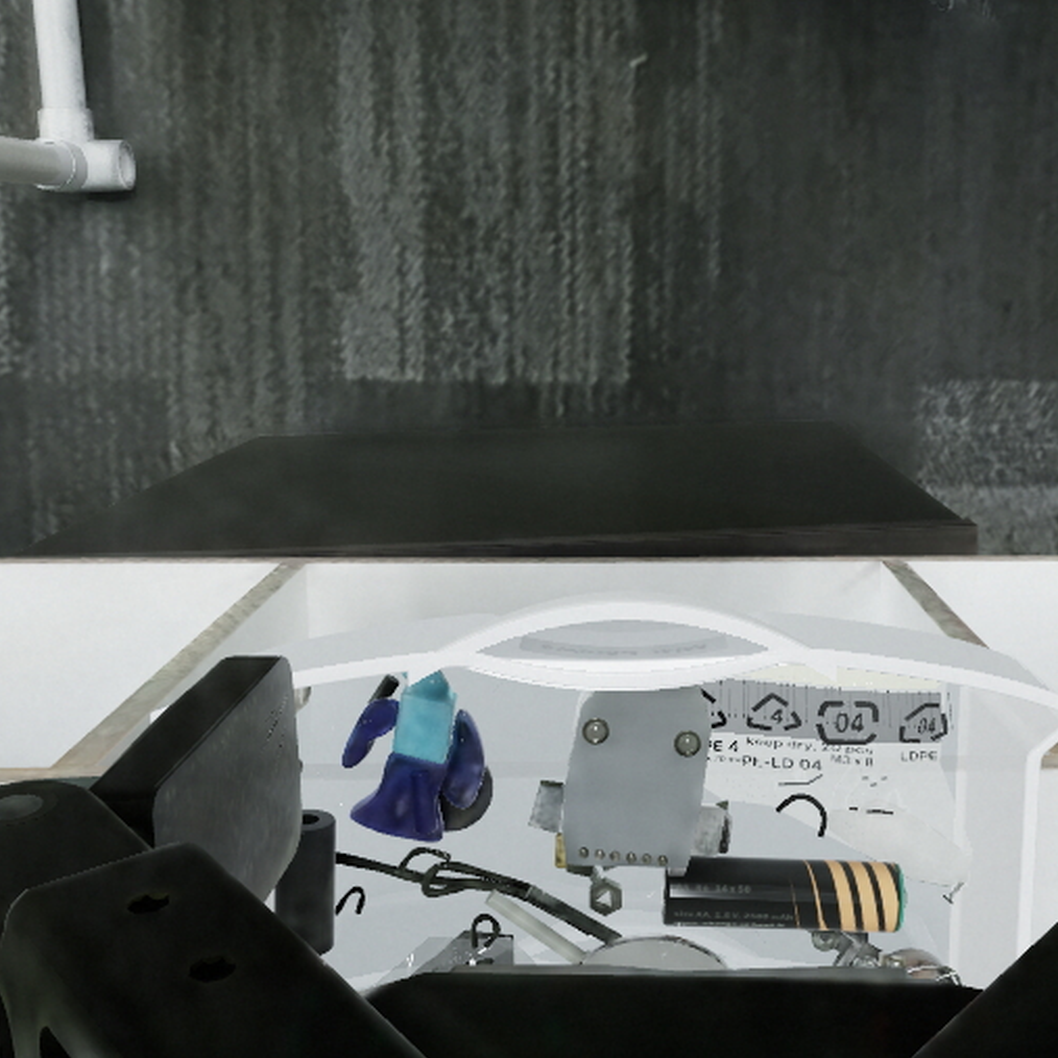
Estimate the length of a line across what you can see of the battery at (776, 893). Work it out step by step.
Actual size ~ 5.0 cm
Edge pixels: (661, 890), (907, 897)
Size in pixels = sqrt((907 - 661)**2 + (897 - 890)**2) = 246 px
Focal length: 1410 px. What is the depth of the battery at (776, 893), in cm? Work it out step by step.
Depth = focal length * actual size / size in pixels = 1410 * 5.0 / 246 = 28.7 cm
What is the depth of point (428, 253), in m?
1.214
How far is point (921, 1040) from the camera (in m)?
0.080
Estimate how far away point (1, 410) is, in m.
1.211
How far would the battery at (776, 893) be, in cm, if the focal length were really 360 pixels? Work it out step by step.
Depth = focal length * actual size / size in pixels = 360 * 5.0 / 246 = 7.3 cm
